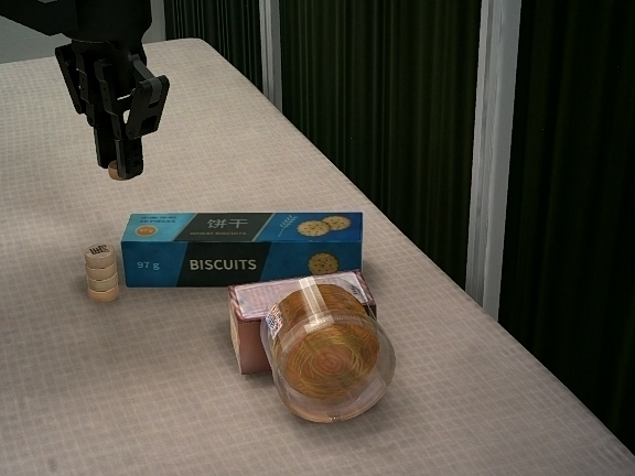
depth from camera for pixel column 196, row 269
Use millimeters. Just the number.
956
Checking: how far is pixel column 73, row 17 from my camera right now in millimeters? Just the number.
857
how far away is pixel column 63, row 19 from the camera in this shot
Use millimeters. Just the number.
852
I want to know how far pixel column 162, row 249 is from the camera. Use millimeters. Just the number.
945
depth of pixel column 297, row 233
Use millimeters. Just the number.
950
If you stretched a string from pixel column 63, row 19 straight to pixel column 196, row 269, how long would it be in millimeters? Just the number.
231
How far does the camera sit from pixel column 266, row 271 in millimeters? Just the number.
955
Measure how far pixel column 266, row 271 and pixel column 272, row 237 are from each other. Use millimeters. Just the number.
31
